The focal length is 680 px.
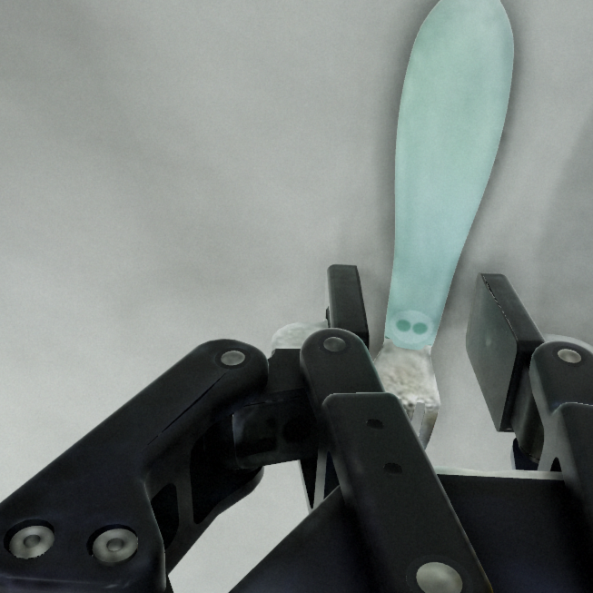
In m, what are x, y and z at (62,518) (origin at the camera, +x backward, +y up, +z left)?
(-0.085, -0.027, 0.029)

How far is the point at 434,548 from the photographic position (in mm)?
77

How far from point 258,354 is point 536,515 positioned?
0.053m

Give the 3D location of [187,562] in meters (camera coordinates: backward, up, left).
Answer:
(-0.281, -0.109, 0.045)

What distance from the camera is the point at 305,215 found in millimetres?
172

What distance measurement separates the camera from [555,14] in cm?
13.4

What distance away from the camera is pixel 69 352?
219 mm

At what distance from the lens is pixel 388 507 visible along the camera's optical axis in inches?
3.24

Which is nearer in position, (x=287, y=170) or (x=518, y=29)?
(x=518, y=29)

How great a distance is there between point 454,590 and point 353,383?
0.046 meters

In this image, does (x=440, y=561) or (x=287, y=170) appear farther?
(x=287, y=170)

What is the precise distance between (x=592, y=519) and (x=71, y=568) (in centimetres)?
6.2

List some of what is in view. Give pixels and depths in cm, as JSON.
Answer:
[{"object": "fork", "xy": [446, 114], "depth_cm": 14.0}]

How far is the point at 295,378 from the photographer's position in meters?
0.125

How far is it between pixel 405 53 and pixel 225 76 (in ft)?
0.132

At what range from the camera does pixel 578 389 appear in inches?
4.55

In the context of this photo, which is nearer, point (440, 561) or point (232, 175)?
point (440, 561)

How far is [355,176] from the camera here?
0.163m
